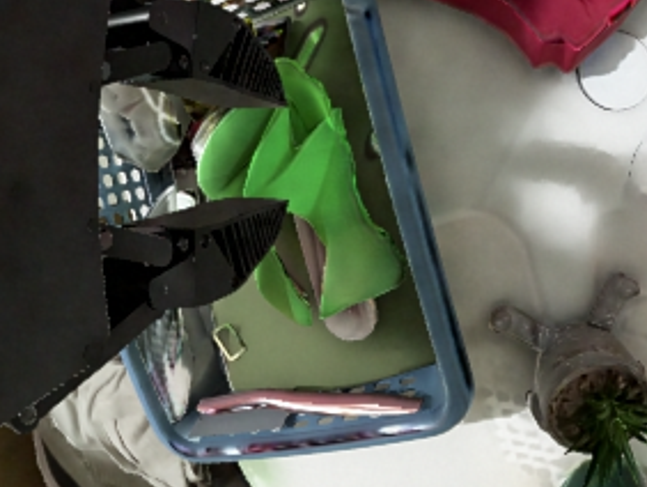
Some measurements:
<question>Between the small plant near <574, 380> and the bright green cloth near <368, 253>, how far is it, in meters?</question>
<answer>0.134 meters</answer>
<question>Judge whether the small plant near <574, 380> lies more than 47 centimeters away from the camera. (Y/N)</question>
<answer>N</answer>
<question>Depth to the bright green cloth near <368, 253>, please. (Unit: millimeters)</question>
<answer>272 millimeters</answer>
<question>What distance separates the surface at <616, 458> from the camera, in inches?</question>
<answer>8.2 inches</answer>
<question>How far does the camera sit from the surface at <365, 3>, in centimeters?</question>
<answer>23.1 centimeters</answer>
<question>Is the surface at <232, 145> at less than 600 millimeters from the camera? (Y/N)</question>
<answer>Y</answer>
